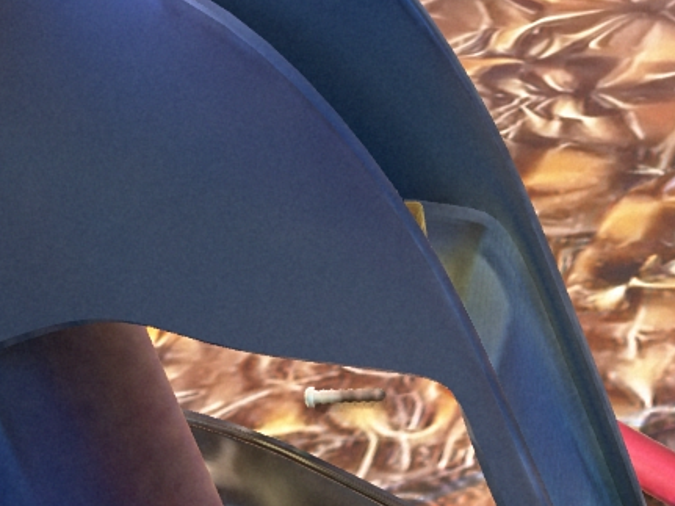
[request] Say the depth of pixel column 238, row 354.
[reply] 49.8 centimeters.
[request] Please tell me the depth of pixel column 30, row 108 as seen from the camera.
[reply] 17.9 centimeters.
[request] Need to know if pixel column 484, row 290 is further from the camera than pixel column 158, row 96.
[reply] Yes.
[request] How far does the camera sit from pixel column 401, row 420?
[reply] 46.4 centimeters.
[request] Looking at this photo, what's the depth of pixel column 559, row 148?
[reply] 56.3 centimeters.
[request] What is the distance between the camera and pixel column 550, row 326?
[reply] 21.7 centimeters.
